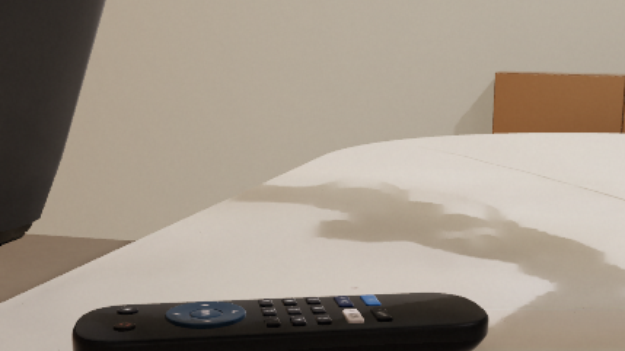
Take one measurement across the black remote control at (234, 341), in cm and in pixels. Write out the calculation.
Physical size ≈ 13.4 cm
Edges: (73, 348), (488, 331)
Size in pixels = √((488 - 73)² + (348 - 331)²) = 415 px
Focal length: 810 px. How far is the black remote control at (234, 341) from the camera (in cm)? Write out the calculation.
Distance from the camera = focal length · physical size / size in pixels = 810 · 13.4 / 415 = 26.2 cm
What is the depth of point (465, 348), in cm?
27.7
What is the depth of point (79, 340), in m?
0.252
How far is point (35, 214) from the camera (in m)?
0.454
